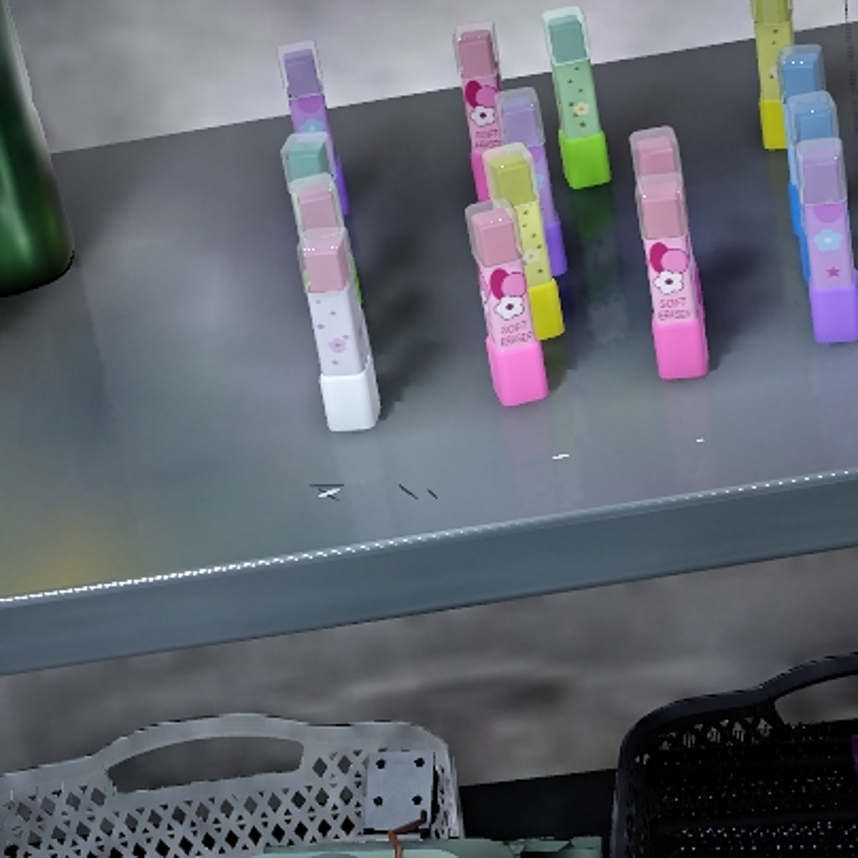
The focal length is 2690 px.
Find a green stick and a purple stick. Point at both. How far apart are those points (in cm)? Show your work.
Green stick: at (585, 153), depth ~ 112.2 cm
Purple stick: at (833, 275), depth ~ 96.9 cm
Difference in the image plane ~ 10.3 cm
Depth difference = 112.2 - 96.9 = 15.3 cm
Straight-line distance = sqrt(difference in the image plane**2 + depth difference**2) = sqrt(10.3**2 + 15.3**2) = 18.4 cm
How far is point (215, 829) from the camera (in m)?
1.420
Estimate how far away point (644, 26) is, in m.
1.261
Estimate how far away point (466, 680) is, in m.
1.430
